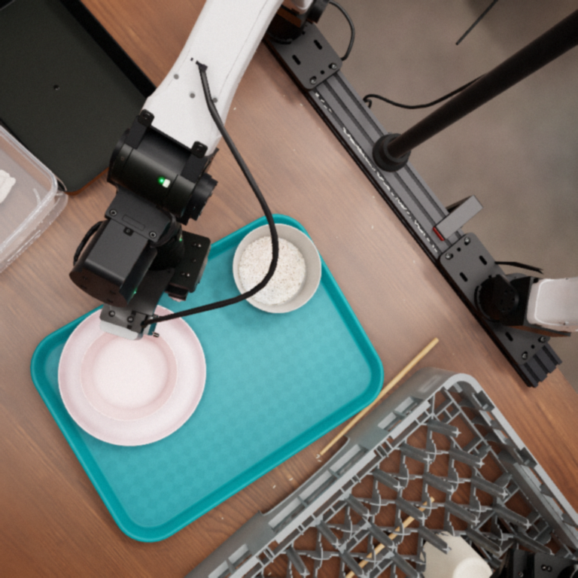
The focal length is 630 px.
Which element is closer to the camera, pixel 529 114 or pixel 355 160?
pixel 355 160

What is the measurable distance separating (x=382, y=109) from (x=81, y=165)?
1113 millimetres

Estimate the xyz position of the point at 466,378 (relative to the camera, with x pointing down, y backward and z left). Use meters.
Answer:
(0.117, -0.820, -0.233)

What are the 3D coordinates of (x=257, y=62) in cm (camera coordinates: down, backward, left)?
(-32.6, -90.4, 4.6)

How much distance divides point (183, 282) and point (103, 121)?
319mm

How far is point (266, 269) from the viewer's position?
0.860m

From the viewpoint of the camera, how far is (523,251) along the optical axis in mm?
1805

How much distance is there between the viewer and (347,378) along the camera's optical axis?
88.7 centimetres

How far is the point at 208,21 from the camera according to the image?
18.47 inches

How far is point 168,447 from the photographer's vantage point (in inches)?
32.67

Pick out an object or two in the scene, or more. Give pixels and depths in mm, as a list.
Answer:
- wooden chopstick (393,382): 898 mm
- pale pink bowl (142,366): 826 mm
- grey dishwasher rack (275,518): 802 mm

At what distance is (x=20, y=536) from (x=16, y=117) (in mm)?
540

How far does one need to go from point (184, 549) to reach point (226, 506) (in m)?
0.075

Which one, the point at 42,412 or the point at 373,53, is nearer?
the point at 42,412

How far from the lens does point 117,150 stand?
0.518 meters

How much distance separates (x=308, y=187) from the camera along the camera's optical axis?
904mm

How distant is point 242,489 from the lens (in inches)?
33.47
